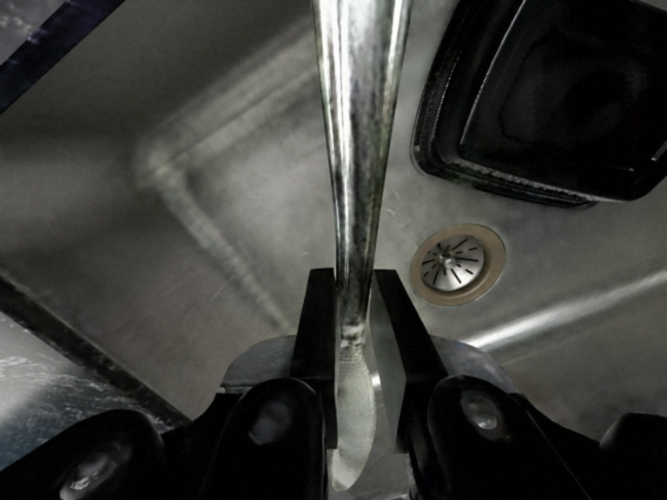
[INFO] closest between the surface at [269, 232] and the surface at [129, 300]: the surface at [129, 300]
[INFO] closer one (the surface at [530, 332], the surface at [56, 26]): the surface at [56, 26]
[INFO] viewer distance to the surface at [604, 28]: 0.15 m
